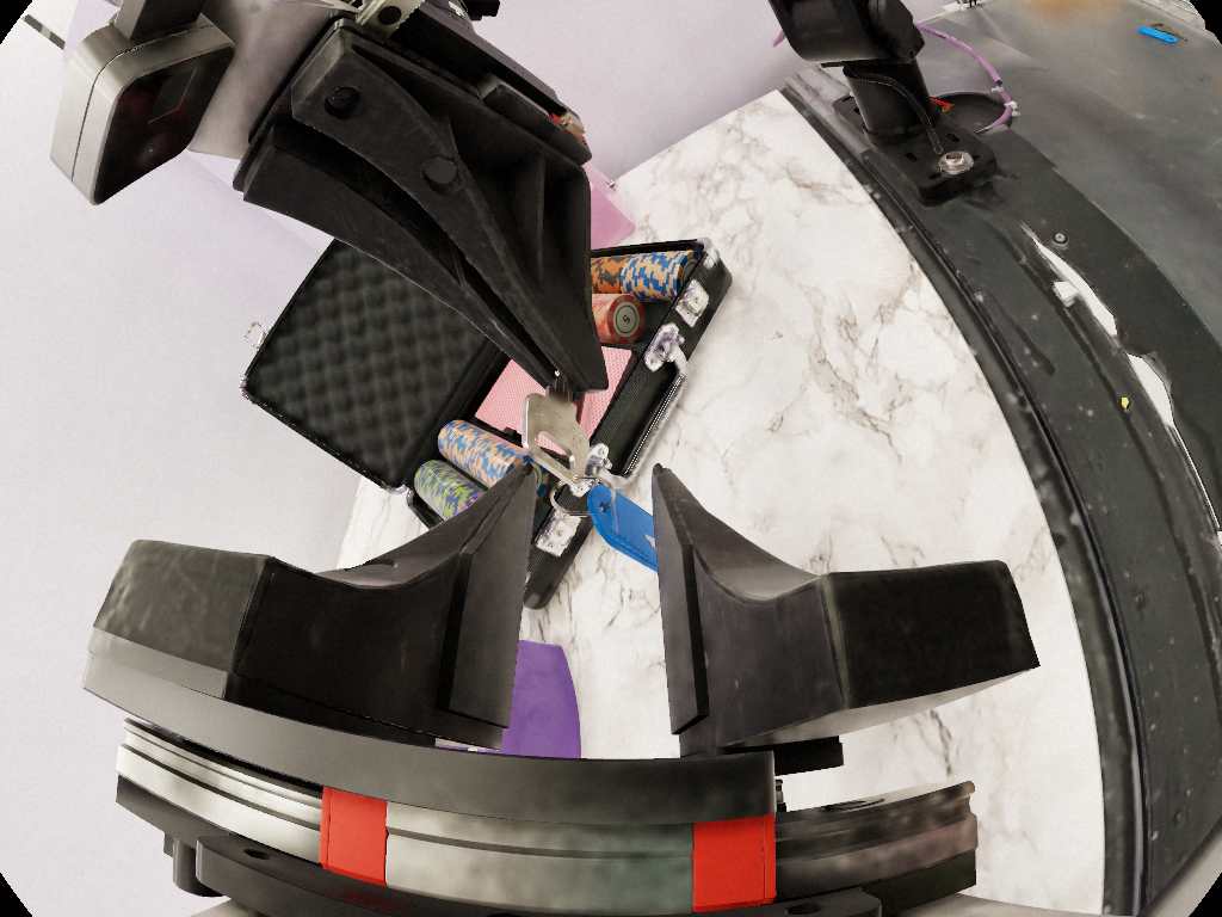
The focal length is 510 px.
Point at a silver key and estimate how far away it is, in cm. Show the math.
Position in the image: (550, 417)
Endpoints: (538, 392), (569, 485)
Apparent size = √((569 − 538)² + (485 − 392)²) = 98 px
True size ≈ 2.7 cm
Distance = focal length × true size ÷ apparent size = 510 × 2.7 ÷ 98 = 14.1 cm
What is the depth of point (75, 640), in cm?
29.8
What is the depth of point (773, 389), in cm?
30.1
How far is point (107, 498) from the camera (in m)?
0.380
